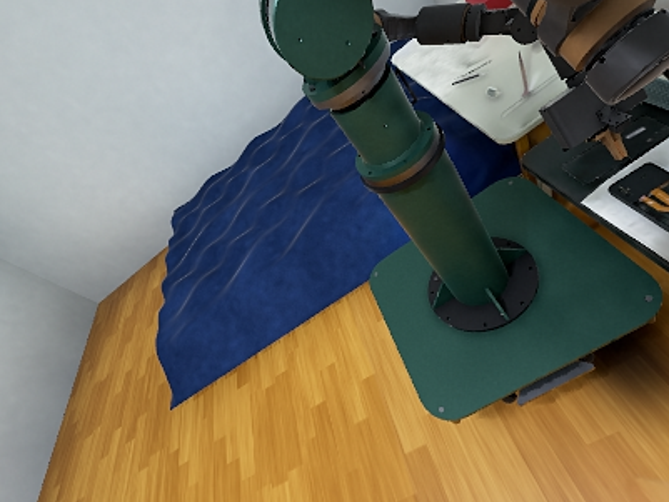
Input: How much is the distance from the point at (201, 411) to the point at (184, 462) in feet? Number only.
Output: 0.7
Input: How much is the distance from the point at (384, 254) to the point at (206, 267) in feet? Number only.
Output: 3.2
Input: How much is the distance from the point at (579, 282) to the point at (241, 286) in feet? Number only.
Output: 4.0
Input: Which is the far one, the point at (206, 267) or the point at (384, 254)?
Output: point at (206, 267)
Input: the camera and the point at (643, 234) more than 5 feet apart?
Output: No.
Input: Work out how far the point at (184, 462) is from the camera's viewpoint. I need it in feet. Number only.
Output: 4.7
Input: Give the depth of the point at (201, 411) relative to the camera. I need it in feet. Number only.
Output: 5.1
